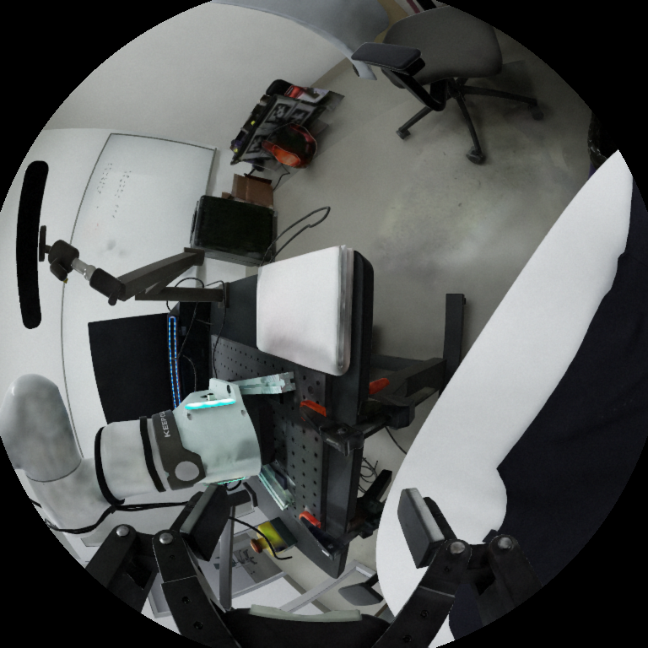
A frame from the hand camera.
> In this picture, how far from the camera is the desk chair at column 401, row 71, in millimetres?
258 millimetres
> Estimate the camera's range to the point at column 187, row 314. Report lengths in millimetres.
592 millimetres
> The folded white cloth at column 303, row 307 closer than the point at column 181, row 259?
yes
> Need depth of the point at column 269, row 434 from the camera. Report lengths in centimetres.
34.8 centimetres
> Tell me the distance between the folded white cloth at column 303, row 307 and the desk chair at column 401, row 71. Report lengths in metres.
0.522 metres
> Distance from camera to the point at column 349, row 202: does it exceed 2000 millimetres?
no
